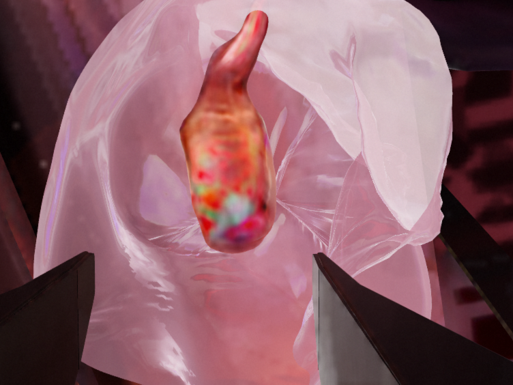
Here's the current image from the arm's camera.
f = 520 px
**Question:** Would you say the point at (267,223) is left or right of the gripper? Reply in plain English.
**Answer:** Relative to my fingers, the point at (267,223) is on my right.

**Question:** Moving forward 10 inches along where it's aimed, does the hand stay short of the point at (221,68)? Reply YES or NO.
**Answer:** NO

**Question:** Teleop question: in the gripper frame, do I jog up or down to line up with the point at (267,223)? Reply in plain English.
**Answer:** For pointing at the point at (267,223), the required vertical shift in gripper coordinates is down.

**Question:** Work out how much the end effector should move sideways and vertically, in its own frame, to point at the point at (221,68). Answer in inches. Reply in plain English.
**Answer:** To line the gripper up with the point at (221,68) in its own frame, it should move 0.1 inches to the left and 2.9 inches up.

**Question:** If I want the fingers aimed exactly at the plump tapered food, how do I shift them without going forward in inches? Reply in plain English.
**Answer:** Aligning the claw with the plump tapered food in the gripper's own frame takes 0.3 inches to the right and 1.0 inches up.

